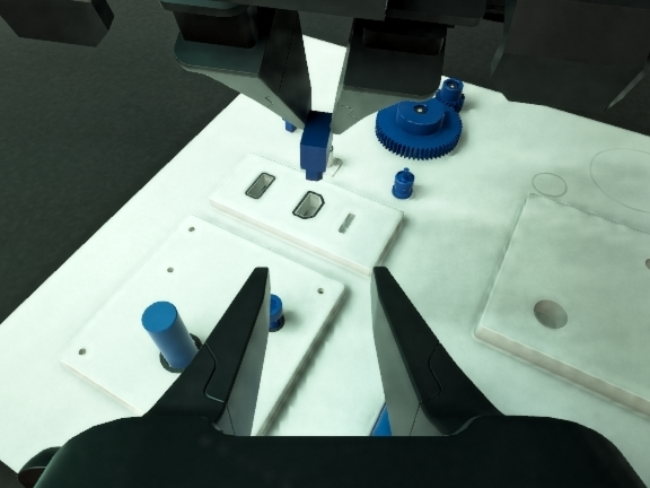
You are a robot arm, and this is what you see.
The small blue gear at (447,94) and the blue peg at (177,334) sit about 26.3 cm from each other.
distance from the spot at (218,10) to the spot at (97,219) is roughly 22.3 cm
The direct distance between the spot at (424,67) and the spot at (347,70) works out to 2.4 cm.
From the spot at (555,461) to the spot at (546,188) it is 32.2 cm.
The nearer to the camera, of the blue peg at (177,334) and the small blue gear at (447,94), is the blue peg.
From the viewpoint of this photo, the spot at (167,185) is 31.9 cm away.
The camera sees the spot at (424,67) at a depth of 14.3 cm.
